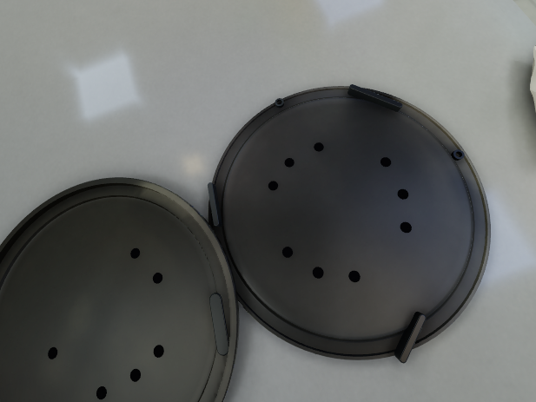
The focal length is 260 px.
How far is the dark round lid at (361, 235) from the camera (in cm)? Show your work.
Physical size ≈ 20.4 cm
Edges: (247, 121), (450, 324)
Size in pixels = √((450 − 247)² + (324 − 121)²) = 287 px
Distance from the camera = focal length × physical size / size in pixels = 260 × 20.4 / 287 = 18.5 cm
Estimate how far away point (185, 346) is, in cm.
17.4
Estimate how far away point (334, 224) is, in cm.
18.5
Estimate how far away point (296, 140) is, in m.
0.206
